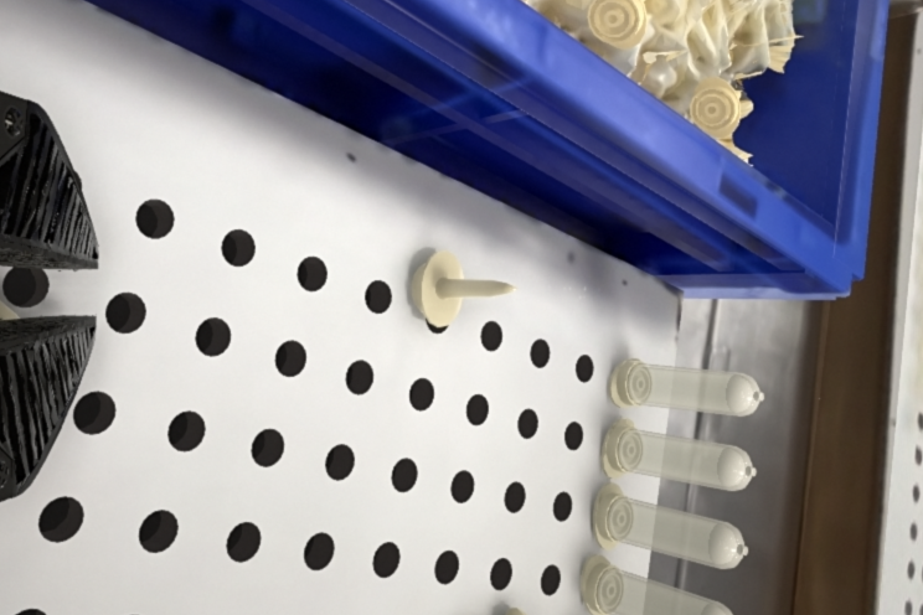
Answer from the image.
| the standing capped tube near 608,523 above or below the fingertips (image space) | Below |
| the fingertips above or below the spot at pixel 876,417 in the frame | Above |
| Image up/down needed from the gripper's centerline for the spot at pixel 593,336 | Down |
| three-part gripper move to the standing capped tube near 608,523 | Right by 13.5 centimetres, then down by 8.3 centimetres, then forward by 13.2 centimetres |
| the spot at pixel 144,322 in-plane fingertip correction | Right by 0.7 centimetres, then down by 0.8 centimetres |
